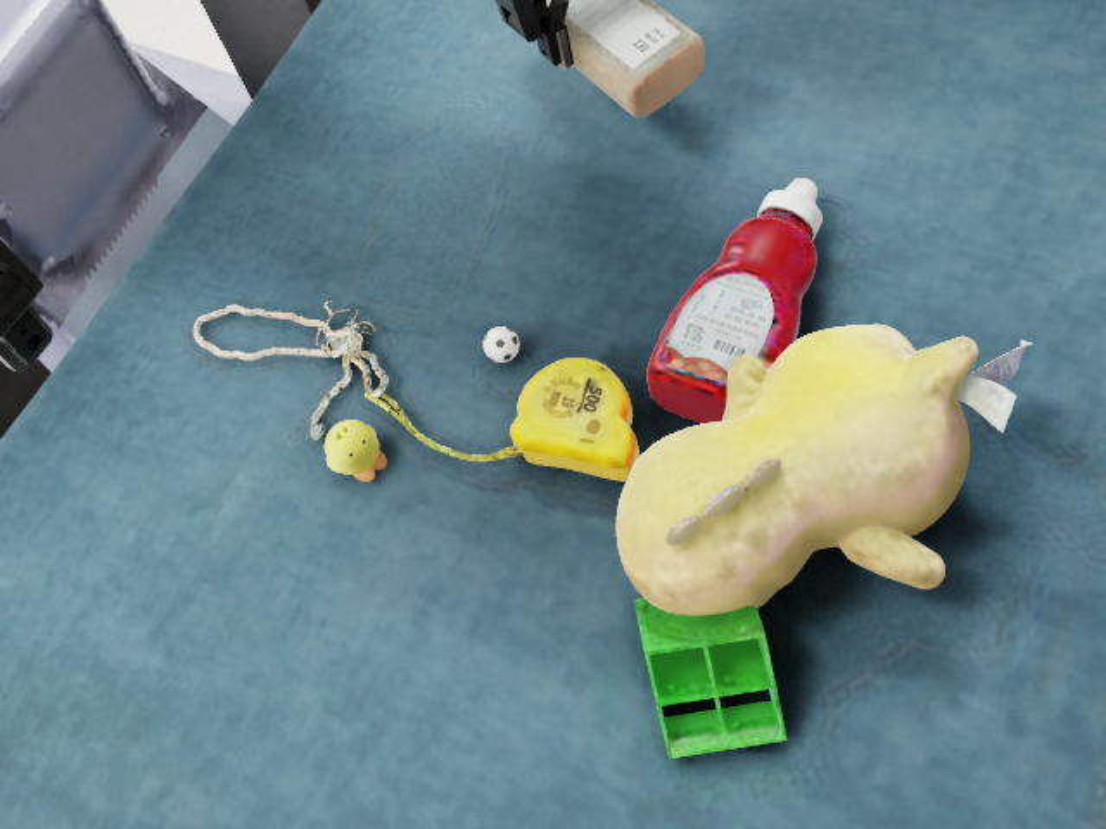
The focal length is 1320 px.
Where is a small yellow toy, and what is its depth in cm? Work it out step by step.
Pixel: (346, 446)
Edges: (325, 438), (386, 460)
Apparent span = √((386 − 325)² + (460 − 438)²) = 65 px
Actual span ≈ 4.1 cm
Distance = focal length × actual span ÷ apparent span = 1320 × 4.1 ÷ 65 = 83.3 cm
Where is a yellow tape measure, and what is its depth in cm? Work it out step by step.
Pixel: (598, 420)
Edges: (518, 402), (630, 425)
Apparent span = √((630 − 518)² + (425 − 402)²) = 114 px
Actual span ≈ 7.0 cm
Distance = focal length × actual span ÷ apparent span = 1320 × 7.0 ÷ 114 = 81.1 cm
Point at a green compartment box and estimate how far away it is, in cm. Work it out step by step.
Pixel: (737, 664)
Edges: (651, 682), (770, 657)
Apparent span = √((770 − 651)² + (682 − 657)²) = 122 px
Actual span ≈ 6.8 cm
Distance = focal length × actual span ÷ apparent span = 1320 × 6.8 ÷ 122 = 73.6 cm
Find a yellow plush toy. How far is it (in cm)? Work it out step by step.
Pixel: (842, 413)
Edges: (622, 489), (969, 447)
Apparent span = √((969 − 622)² + (489 − 447)²) = 350 px
Actual span ≈ 18.5 cm
Distance = focal length × actual span ÷ apparent span = 1320 × 18.5 ÷ 350 = 69.8 cm
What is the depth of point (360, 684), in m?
0.770
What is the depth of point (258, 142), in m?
0.976
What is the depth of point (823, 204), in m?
0.875
